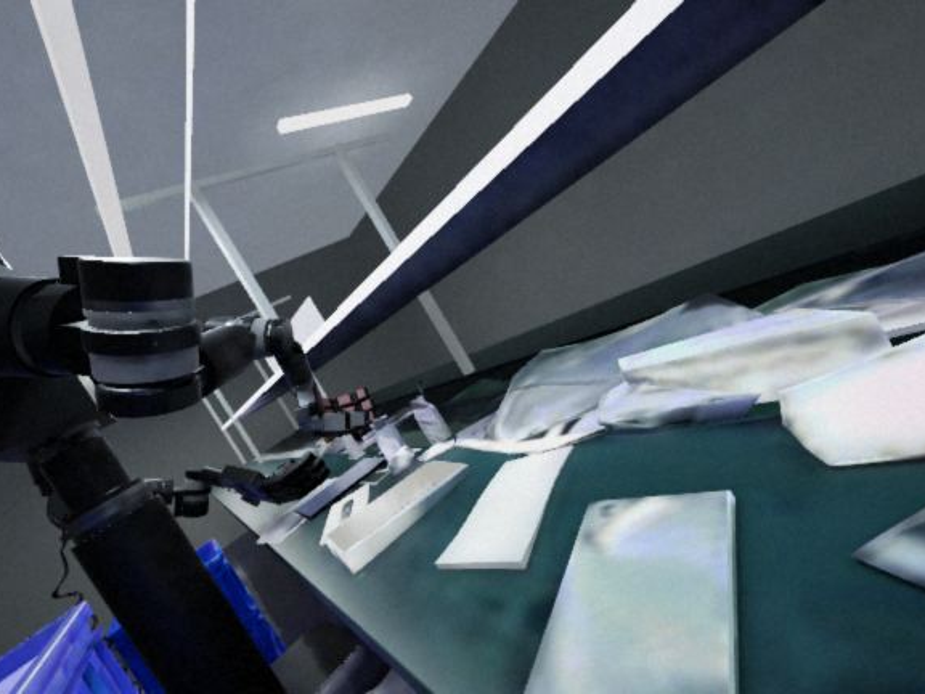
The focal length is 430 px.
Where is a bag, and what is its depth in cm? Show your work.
Location: (619, 407)
Edge pixels: (597, 407), (760, 395)
Apparent size = √((760 − 597)² + (407 − 395)²) = 163 px
True size ≈ 20.1 cm
Depth = focal length × true size / apparent size = 430 × 20.1 / 163 = 53.0 cm
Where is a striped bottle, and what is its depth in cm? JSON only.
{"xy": [391, 439], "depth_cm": 97.5}
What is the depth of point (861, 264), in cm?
66.8
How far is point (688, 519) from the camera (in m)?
0.356
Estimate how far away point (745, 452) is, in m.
0.405
